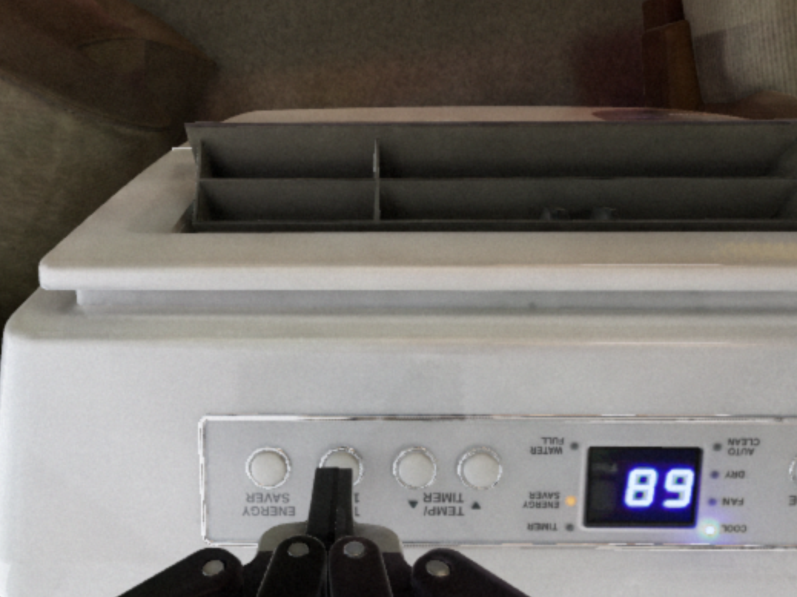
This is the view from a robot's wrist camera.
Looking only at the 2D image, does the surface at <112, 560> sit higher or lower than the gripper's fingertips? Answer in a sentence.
The surface at <112, 560> is lower in the 2D image.
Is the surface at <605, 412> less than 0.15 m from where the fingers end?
Yes.
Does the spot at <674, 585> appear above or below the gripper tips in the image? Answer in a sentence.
In the image, the spot at <674, 585> is below the gripper tips.
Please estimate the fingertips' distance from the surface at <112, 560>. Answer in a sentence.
The Euclidean distance from the gripper fingertips to the surface at <112, 560> is 3.6 in.
